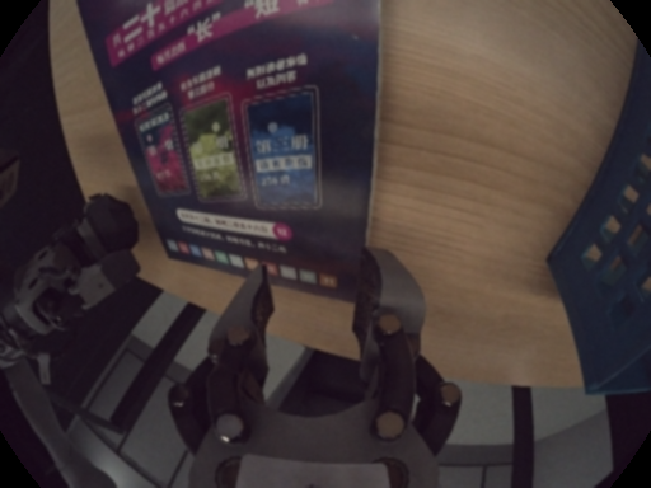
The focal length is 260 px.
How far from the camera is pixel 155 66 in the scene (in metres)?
0.11

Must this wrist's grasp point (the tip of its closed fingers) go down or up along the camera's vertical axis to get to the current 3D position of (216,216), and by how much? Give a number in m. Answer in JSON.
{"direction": "up", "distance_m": 0.030}

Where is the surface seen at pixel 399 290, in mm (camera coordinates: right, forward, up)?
(26, 86, -16)

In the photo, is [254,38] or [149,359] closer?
[254,38]

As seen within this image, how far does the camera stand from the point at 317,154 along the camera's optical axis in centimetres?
12.0

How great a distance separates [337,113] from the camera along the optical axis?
10.5 cm

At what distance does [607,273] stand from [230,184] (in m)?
0.26

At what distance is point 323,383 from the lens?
0.53 meters

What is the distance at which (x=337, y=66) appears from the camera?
91 millimetres

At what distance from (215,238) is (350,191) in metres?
0.11

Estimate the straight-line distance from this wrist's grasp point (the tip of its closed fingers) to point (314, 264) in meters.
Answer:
0.04

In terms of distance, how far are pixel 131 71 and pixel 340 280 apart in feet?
0.66

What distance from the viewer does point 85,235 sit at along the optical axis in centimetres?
15.7

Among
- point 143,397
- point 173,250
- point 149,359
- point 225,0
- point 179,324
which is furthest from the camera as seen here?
point 179,324

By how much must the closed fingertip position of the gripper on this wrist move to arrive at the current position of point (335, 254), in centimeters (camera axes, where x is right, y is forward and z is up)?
(1.2, 2.4, 0.5)

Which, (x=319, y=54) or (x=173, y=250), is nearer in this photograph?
(x=319, y=54)

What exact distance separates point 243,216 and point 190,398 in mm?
114

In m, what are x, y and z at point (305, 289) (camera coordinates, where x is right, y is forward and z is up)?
(-0.015, 0.188, -0.033)

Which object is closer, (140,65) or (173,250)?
(140,65)

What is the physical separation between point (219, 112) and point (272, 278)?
12.3cm

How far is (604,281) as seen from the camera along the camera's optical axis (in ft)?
0.35

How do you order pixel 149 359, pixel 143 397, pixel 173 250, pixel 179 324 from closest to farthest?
pixel 173 250, pixel 143 397, pixel 149 359, pixel 179 324

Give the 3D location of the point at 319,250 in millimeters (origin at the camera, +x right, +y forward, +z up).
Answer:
(-4, 159, -4)

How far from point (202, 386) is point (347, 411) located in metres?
0.05

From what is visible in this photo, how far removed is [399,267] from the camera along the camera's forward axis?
0.09 metres

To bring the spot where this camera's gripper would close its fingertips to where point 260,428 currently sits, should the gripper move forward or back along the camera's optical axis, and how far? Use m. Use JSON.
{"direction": "back", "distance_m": 0.075}

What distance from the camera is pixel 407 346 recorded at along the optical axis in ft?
0.24
